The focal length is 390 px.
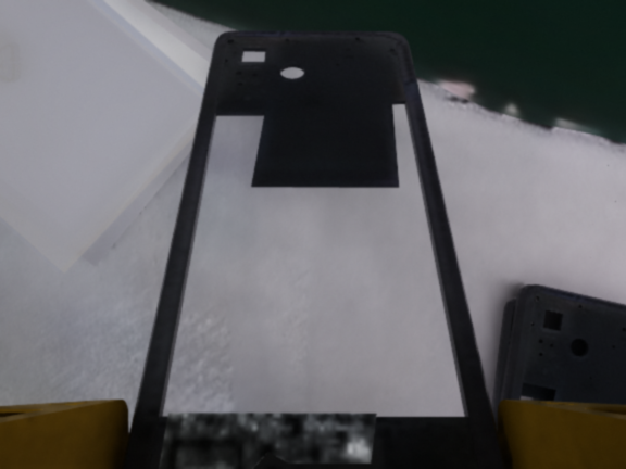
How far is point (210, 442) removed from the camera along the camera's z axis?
0.255 ft

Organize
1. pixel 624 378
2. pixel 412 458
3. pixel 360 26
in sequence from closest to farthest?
pixel 412 458, pixel 624 378, pixel 360 26

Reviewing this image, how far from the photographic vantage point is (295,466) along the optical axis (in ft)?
0.25

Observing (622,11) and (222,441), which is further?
(622,11)

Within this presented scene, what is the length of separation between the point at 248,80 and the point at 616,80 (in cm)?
21.7

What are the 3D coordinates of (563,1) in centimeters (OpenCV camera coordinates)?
(14.5, -13.5, 22.9)

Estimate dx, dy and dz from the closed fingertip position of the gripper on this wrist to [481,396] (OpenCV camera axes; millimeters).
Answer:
(35, -6, -1)

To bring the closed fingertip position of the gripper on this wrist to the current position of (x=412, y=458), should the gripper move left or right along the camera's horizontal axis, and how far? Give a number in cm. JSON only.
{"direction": "right", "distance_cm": 1.9}

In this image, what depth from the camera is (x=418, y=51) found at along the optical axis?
0.22 metres

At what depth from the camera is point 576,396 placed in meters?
0.18

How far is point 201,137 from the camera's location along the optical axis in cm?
12.2

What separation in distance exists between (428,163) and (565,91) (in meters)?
0.16

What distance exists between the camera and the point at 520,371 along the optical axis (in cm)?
18.4

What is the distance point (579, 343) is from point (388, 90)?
16.0cm

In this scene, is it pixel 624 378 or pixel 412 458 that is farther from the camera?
pixel 624 378

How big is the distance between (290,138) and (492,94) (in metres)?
0.15

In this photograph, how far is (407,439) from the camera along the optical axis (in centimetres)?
7.9

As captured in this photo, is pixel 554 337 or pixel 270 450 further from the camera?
pixel 554 337

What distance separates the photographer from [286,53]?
146 millimetres

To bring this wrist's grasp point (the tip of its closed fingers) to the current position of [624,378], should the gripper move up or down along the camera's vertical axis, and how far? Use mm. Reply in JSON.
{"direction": "down", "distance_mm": 28}

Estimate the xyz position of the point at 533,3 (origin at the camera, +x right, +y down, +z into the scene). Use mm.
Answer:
(127, -133, 227)

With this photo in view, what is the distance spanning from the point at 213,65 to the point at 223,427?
0.390 feet

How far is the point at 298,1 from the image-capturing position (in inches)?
8.60

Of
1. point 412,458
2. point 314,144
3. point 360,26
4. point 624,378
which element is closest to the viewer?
point 412,458

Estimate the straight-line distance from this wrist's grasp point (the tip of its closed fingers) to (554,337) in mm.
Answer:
155

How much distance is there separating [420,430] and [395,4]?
0.22 m

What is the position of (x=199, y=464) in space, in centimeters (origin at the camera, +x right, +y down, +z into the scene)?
(-2.2, 4.5, 7.6)
